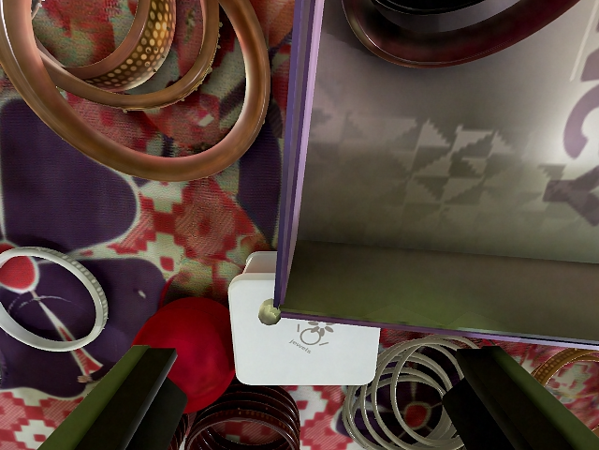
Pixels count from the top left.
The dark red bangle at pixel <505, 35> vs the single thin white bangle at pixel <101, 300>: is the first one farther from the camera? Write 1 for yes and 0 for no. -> 0
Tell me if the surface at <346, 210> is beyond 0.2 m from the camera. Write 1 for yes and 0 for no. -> 0
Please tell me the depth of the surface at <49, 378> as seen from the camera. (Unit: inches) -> 5.9 in
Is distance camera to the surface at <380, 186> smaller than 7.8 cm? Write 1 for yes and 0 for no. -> 0
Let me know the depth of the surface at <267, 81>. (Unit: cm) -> 8.6 cm
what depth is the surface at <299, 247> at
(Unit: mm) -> 105 mm
